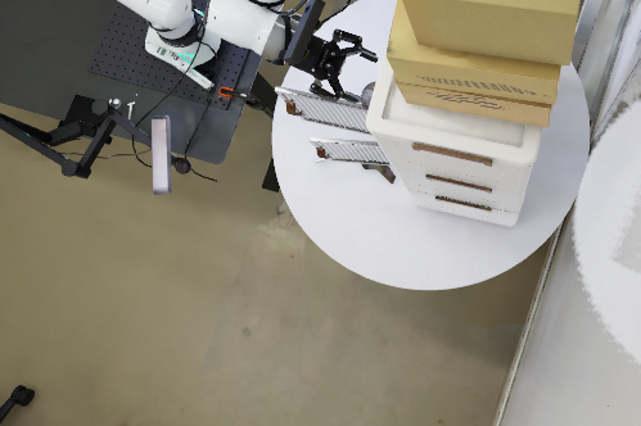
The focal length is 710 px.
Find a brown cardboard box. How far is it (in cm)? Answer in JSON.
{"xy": [491, 108], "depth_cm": 112.5}
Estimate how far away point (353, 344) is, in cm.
259.7
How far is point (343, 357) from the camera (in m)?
2.588
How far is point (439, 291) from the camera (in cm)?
262.2
